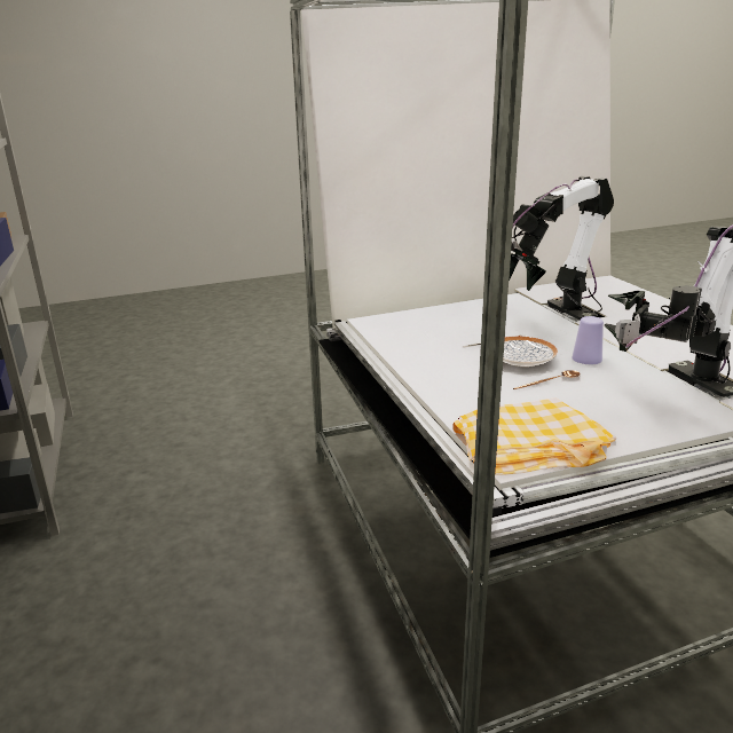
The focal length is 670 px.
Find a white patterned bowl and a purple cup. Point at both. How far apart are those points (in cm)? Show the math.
White patterned bowl: at (522, 346), depth ≈ 206.8 cm
Purple cup: at (590, 326), depth ≈ 192.1 cm
Offset in the image plane ≈ 15.7 cm
Depth offset = 206.8 - 192.1 = 14.7 cm
Distance = sqrt(offset in the image plane^2 + depth offset^2) = sqrt(15.7^2 + 14.7^2) = 21.5 cm
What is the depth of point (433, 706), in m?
1.822
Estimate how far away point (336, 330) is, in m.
2.419
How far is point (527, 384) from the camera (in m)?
1.848
